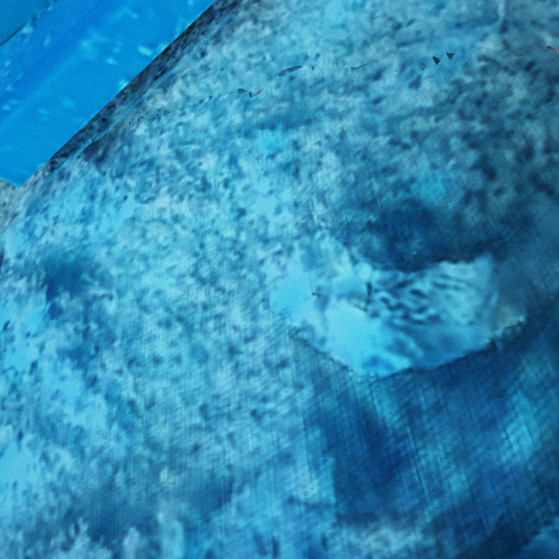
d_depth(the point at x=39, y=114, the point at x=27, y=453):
37 millimeters.
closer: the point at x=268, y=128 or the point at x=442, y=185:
The point at x=442, y=185.
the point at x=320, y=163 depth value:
176 millimeters.
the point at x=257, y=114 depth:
204 millimeters.
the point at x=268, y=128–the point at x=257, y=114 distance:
13 millimeters.
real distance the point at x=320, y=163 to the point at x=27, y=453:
161 millimeters.
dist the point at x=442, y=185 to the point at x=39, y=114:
184 millimeters.
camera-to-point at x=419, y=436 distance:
125 millimeters.
